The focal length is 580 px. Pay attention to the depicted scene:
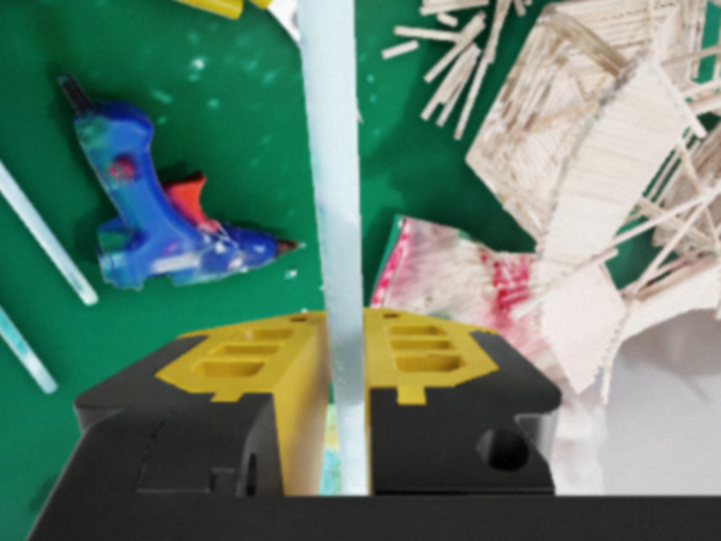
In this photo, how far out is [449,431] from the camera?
0.070 meters

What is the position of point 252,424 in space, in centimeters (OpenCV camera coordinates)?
(-1.2, 1.8, 6.6)

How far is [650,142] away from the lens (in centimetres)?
30.0

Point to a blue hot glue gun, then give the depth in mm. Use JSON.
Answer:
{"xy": [171, 238], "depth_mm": 306}

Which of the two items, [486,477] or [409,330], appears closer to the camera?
[486,477]

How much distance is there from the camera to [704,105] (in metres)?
0.301

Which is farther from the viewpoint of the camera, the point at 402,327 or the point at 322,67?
the point at 402,327

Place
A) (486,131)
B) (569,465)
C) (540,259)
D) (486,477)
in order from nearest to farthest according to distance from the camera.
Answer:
(486,477) → (540,259) → (486,131) → (569,465)

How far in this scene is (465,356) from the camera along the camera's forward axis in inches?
3.61

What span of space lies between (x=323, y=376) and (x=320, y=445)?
0.015 meters

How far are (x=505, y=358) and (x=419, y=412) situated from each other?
0.94 inches

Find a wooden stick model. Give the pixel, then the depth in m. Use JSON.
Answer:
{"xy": [604, 133], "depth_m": 0.290}

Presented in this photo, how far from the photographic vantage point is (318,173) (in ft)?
0.293

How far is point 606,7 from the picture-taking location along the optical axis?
0.370 meters

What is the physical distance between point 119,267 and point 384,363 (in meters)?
0.250

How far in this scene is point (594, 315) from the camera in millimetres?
400

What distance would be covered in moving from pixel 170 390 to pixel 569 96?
402mm

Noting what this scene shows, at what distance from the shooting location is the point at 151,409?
0.071 m

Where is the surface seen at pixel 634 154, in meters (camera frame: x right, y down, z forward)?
(0.148, -0.062, 0.302)
